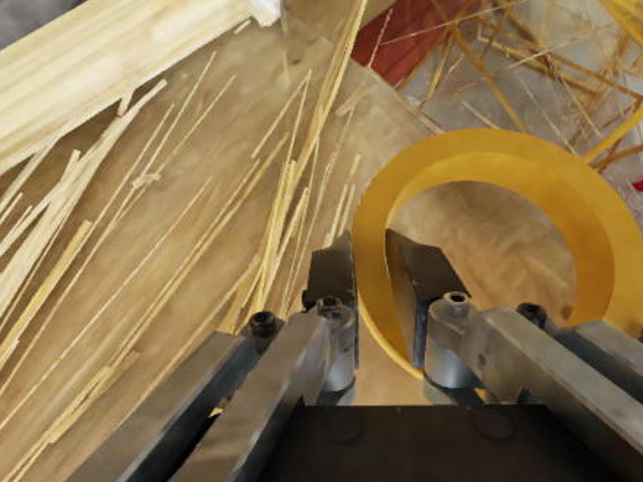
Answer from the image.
The distance between the camera and the point at <284, 31> comes out to 0.26 metres.
The actual distance between the point at <634, 245> and the point at <28, 463> is close to 0.27 metres.
Of the point at <582, 453> and the point at <347, 243>, the one farther from the camera is the point at <347, 243>.
